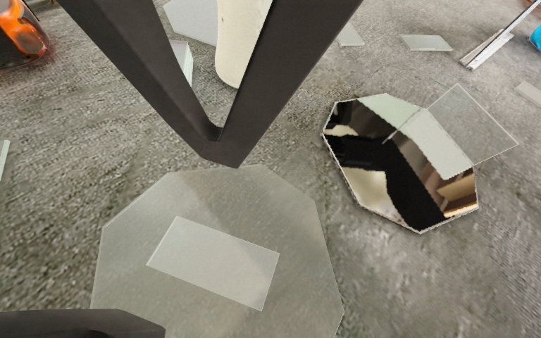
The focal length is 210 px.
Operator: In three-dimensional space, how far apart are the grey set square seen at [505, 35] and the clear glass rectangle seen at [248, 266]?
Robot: Around 555mm
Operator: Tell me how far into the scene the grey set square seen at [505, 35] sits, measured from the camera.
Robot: Around 353mm
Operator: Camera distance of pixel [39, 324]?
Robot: Around 36mm
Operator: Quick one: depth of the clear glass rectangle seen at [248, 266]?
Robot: Around 127mm
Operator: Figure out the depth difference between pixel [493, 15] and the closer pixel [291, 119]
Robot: Around 204mm
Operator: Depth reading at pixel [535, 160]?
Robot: Around 221mm
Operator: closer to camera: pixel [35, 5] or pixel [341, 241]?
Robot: Pixel [341, 241]
